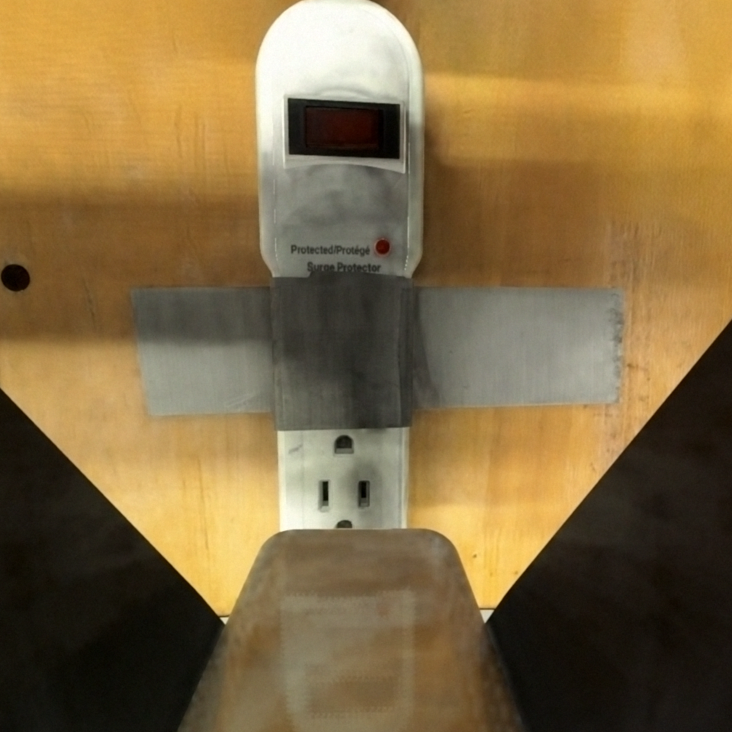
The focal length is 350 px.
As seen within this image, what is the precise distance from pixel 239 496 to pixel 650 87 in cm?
22.5

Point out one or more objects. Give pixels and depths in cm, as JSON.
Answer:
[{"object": "duct tape", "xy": [323, 363], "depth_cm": 10.9}, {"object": "white power strip", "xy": [342, 61], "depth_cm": 9.8}]

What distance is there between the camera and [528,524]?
151 mm

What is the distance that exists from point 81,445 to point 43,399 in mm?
22

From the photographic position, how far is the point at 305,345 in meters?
0.108

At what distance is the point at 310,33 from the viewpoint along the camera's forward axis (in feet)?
0.325

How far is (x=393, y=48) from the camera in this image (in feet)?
0.335

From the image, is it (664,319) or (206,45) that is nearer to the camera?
(206,45)

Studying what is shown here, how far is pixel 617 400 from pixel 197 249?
0.176 meters

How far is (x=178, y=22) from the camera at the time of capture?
0.123 meters

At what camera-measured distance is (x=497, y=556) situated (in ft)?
0.497

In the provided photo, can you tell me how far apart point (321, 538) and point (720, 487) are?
0.202 feet

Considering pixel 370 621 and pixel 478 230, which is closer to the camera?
pixel 370 621

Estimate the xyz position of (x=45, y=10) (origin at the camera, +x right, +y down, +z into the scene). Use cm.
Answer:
(-10.8, -12.0, 12.0)

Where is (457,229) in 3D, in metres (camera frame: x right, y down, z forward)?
(0.035, -0.053, 0.137)

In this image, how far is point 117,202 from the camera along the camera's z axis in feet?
0.418

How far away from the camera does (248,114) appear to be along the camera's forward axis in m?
0.128

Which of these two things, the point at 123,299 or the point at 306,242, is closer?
the point at 306,242
